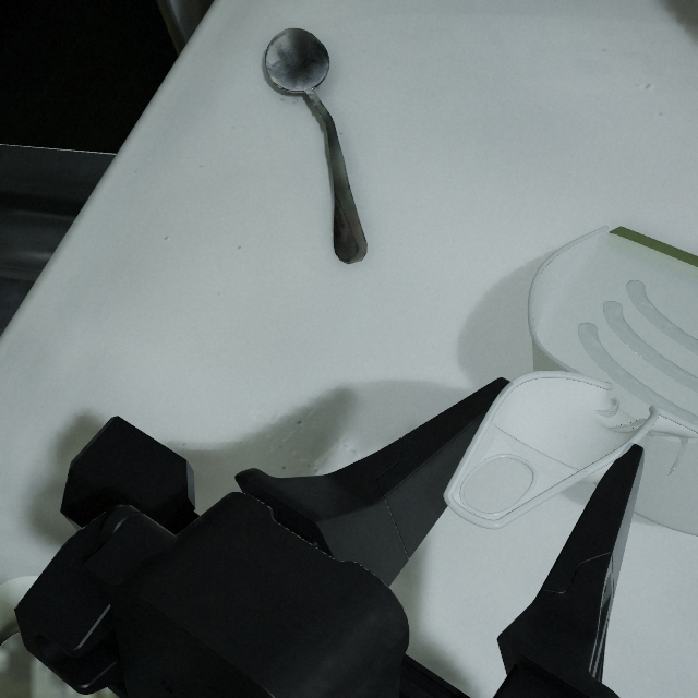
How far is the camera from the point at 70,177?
6.425 feet

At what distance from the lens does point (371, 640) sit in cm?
19.8

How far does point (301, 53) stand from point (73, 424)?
270 millimetres

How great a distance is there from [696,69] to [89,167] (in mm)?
1503

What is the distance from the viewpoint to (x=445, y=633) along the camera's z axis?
0.456 meters

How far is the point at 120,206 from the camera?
2.107ft

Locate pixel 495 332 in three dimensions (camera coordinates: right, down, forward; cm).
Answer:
(7.0, -0.8, 53.8)

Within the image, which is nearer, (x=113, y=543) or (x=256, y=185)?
(x=113, y=543)

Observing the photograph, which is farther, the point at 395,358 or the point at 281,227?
the point at 281,227

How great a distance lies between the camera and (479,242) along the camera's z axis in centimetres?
57.3

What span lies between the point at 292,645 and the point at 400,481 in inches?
3.80

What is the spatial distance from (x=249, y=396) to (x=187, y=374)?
37mm

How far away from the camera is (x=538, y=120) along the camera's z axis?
0.616 metres

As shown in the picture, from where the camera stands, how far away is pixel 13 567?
0.524m

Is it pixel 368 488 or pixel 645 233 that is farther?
pixel 645 233

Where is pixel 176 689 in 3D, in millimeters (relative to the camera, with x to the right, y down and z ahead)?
(-33, 64, 211)

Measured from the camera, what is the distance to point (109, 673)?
22.3 cm

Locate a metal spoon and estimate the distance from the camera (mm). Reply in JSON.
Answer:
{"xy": [287, 58], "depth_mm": 678}
